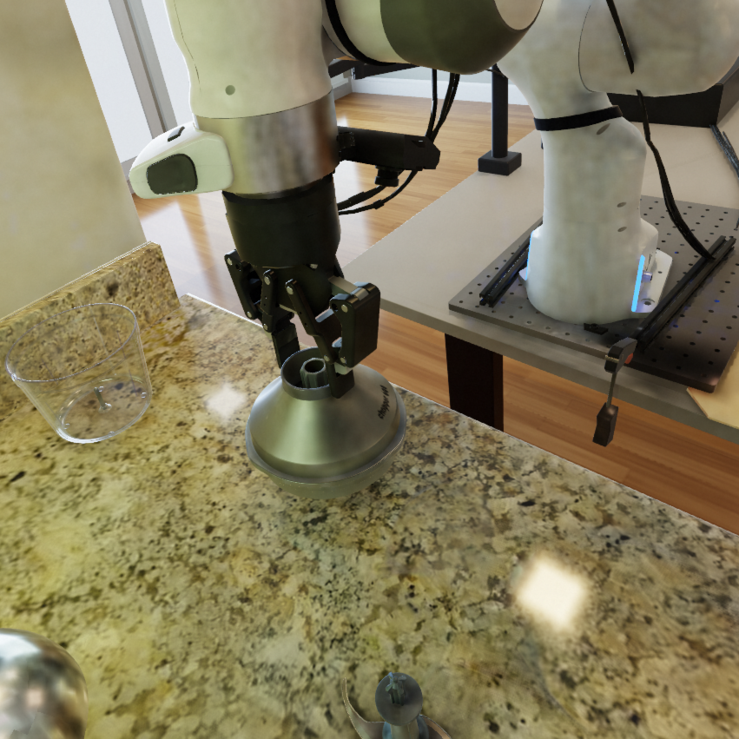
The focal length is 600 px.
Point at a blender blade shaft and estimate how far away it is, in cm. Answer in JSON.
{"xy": [403, 711], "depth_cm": 34.1}
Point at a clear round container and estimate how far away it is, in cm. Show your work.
Pixel: (89, 351)
Edge pixels: (60, 312), (103, 440)
Size in pixels = sqrt((103 - 60)^2 + (440 - 312)^2) = 135 px
True size ≈ 15.6 cm
Distance from the camera = focal length * true size / size in pixels = 600 * 15.6 / 135 = 69.3 cm
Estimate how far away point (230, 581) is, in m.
0.489
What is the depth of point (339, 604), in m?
0.459
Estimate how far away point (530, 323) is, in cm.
79.6
